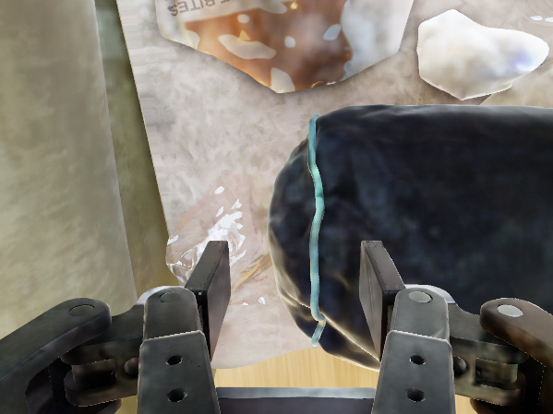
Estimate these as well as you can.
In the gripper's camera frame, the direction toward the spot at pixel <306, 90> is up.
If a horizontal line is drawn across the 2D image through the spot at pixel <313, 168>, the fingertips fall below it.
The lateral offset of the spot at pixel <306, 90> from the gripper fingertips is 1.0 centimetres right.
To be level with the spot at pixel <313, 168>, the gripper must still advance 7.3 centimetres.
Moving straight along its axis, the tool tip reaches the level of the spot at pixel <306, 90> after 21.3 centimetres.
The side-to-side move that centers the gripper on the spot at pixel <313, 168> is 0.9 centimetres right.
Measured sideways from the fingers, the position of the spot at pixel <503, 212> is 9.6 centimetres right.
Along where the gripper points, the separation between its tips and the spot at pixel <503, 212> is 4.9 centimetres.
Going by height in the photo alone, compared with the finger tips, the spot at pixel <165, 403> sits lower.
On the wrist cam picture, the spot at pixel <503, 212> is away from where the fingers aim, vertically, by 0.4 centimetres up.
